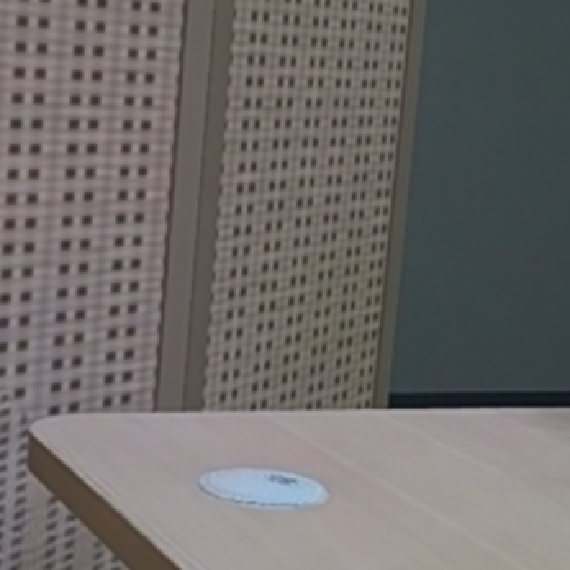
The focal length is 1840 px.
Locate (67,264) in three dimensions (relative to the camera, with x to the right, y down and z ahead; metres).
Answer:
(-0.171, -0.016, 1.456)

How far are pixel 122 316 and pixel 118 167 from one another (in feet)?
0.41

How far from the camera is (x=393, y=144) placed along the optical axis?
1.93 metres

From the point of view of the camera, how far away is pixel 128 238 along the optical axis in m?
1.51

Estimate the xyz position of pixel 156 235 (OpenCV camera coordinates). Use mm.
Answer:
(-107, -41, 1535)

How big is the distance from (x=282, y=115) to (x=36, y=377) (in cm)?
38.6

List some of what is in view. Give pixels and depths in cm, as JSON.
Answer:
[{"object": "white round disc", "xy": [262, 485], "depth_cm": 105.6}]

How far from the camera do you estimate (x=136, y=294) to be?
60.10 inches

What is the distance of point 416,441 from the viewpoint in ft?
3.99

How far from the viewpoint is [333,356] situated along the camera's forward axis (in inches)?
73.67

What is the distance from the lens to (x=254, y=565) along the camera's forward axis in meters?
0.91

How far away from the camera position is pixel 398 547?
96.3cm

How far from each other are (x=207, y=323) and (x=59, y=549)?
0.24 meters

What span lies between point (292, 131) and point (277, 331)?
0.19 m

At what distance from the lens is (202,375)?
161.3cm
